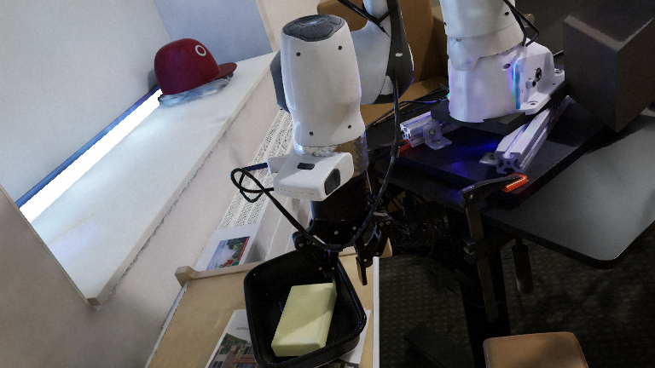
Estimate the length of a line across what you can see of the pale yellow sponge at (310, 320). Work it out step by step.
Actual size: about 7.1 cm
Edges: (281, 314), (329, 325)
Size in pixels = sqrt((329 - 281)^2 + (325 - 314)^2) = 49 px
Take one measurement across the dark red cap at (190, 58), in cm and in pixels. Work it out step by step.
Actual size: about 17.2 cm
Edges: (183, 38), (201, 84)
Size in pixels = sqrt((201 - 183)^2 + (84 - 38)^2) = 49 px
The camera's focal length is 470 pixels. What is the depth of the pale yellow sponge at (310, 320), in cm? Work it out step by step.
Distance from the camera = focal length * actual size / size in pixels = 470 * 7.1 / 49 = 68.1 cm
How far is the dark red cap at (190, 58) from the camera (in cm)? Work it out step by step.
Distance from the camera = focal length * actual size / size in pixels = 470 * 17.2 / 49 = 165.0 cm
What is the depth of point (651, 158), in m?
0.70
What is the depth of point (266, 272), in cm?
74.3
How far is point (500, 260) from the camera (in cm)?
93.4
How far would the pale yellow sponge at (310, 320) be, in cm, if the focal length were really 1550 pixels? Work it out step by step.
Distance from the camera = focal length * actual size / size in pixels = 1550 * 7.1 / 49 = 224.6 cm
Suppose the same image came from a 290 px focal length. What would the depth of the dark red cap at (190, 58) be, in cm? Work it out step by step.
Distance from the camera = focal length * actual size / size in pixels = 290 * 17.2 / 49 = 101.8 cm
